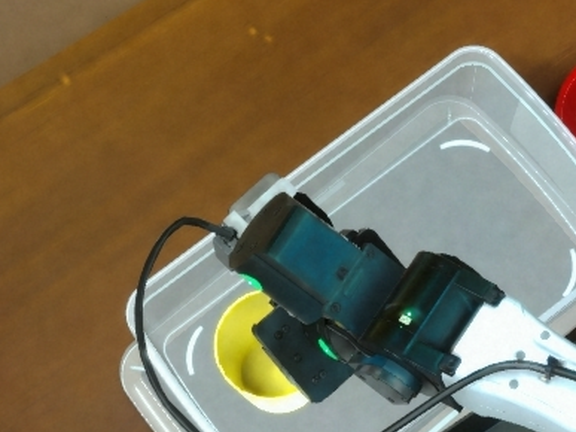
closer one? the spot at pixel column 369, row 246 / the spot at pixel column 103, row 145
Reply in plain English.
The spot at pixel column 369, row 246 is closest.
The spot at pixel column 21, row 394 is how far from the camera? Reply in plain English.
The camera is 6.7 feet from the spot at pixel column 21, row 394.
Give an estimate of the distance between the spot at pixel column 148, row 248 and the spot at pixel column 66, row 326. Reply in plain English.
Best guess: 0.3 feet.
